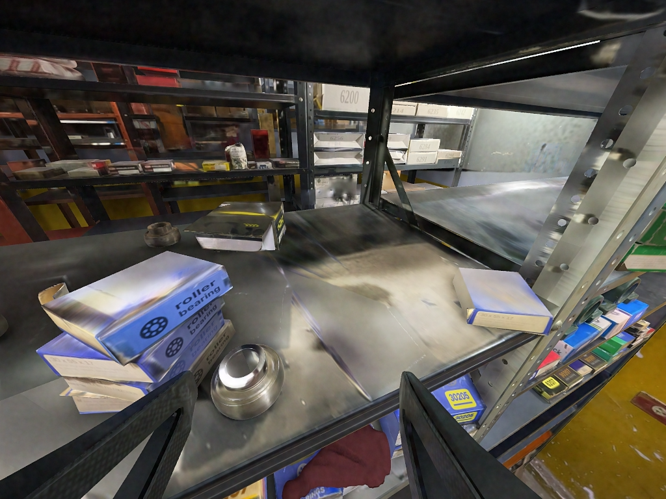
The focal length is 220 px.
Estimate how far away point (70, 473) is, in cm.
4.9
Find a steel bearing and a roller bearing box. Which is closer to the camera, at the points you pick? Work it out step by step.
Steel bearing: pixel (239, 381), depth ≈ 13.9 cm
Roller bearing box: pixel (105, 321), depth ≈ 11.3 cm
Comparison: 11.3 < 13.9
Closer to the camera: roller bearing box
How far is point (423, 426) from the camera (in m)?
0.066
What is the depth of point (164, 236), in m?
0.338
